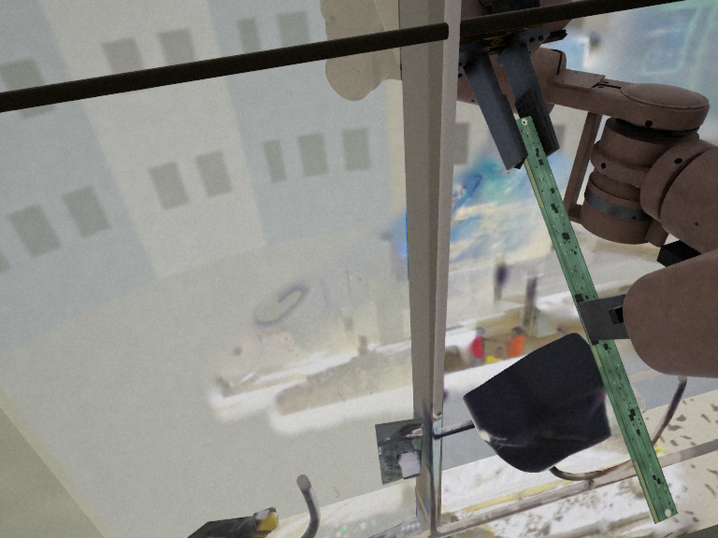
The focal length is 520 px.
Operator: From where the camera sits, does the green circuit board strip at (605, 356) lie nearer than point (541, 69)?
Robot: yep
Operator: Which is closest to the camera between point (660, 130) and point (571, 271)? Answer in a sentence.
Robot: Comparing point (660, 130) and point (571, 271), the smaller distance from the camera belongs to point (571, 271).
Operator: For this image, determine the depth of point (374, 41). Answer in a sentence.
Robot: The picture puts point (374, 41) at a depth of 0.264 m.
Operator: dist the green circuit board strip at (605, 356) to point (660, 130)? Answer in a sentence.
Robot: The real-world distance between the green circuit board strip at (605, 356) and point (660, 130) is approximately 0.265 m.
